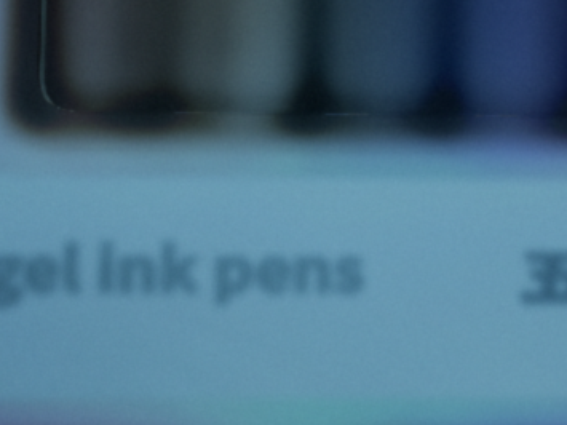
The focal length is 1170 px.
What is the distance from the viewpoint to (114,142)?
9.7cm

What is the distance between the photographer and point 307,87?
0.101 metres

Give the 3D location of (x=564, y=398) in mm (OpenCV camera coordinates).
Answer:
(23, 15, 96)

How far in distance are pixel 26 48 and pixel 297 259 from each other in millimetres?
28

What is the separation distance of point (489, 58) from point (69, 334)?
0.140ft

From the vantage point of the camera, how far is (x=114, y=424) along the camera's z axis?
96 millimetres

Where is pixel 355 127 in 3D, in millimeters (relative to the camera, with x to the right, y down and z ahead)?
(6, -7, 97)

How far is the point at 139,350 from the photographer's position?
96mm

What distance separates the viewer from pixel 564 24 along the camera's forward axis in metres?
0.101

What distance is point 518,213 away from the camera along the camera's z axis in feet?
0.318

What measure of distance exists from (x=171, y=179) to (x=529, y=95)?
0.104ft

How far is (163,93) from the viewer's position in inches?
3.97

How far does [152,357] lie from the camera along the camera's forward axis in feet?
0.315

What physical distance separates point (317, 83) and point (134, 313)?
2.5cm

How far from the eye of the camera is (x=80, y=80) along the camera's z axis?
0.101 metres

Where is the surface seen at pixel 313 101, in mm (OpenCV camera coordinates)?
(3, -10, 101)
